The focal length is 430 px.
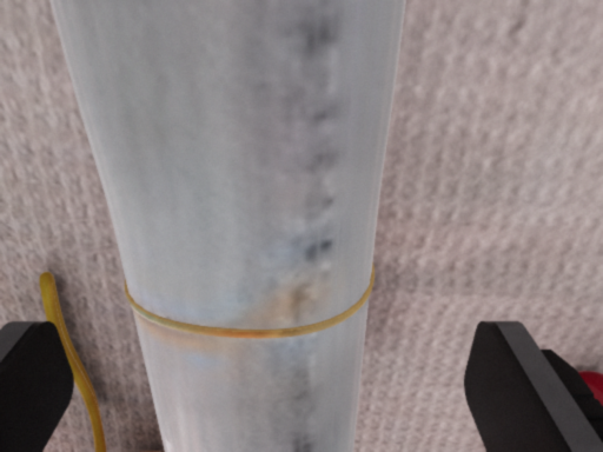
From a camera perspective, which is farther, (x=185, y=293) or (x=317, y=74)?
(x=185, y=293)

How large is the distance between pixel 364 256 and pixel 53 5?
0.09m

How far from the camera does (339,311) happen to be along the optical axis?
0.11 metres

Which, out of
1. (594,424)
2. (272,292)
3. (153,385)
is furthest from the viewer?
(153,385)

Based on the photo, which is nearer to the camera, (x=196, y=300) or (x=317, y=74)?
(x=317, y=74)

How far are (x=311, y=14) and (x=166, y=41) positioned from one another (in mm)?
25

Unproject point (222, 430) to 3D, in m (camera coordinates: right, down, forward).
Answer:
(-0.023, 0.059, 0.124)

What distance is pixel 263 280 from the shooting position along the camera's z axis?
9.8cm

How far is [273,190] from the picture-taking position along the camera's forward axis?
0.286 ft

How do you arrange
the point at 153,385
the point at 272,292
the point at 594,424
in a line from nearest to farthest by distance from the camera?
the point at 594,424
the point at 272,292
the point at 153,385

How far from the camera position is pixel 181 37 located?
72 millimetres

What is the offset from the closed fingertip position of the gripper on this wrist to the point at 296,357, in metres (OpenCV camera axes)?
(0.006, 0.010, 0.017)

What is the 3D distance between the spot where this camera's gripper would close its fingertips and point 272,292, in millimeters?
10

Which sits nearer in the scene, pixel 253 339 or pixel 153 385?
pixel 253 339

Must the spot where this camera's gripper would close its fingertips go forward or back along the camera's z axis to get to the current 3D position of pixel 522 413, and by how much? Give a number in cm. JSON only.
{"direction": "back", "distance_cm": 2.6}

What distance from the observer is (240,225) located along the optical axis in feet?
0.30

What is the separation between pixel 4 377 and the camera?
0.235 ft

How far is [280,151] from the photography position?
0.08 meters

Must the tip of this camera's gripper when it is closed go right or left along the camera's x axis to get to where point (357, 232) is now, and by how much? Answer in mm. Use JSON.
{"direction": "right", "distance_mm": 21}

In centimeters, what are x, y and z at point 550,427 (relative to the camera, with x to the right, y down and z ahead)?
(3.6, 2.9, 6.2)

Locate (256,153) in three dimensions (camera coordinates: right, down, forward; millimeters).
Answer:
(-9, -14, 82)

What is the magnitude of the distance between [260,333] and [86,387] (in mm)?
137

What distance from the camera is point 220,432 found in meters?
0.12

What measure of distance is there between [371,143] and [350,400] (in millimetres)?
85

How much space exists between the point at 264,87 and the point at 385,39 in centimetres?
2.7

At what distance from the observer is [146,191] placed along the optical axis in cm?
9.0

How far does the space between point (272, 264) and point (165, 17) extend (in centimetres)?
5.3
